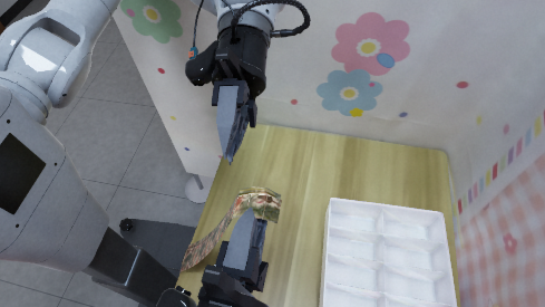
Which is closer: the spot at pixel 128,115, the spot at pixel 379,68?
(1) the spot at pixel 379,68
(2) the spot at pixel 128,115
(1) the spot at pixel 379,68
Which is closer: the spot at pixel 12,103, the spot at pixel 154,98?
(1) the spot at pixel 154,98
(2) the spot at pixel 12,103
(2) the spot at pixel 12,103
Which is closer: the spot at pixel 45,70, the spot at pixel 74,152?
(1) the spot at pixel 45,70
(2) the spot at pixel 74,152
(1) the spot at pixel 45,70
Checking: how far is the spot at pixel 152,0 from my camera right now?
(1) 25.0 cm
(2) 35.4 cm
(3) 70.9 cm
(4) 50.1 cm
(3) 70.9 cm
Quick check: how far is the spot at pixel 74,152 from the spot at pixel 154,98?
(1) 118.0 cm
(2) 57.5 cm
(1) 118.0 cm
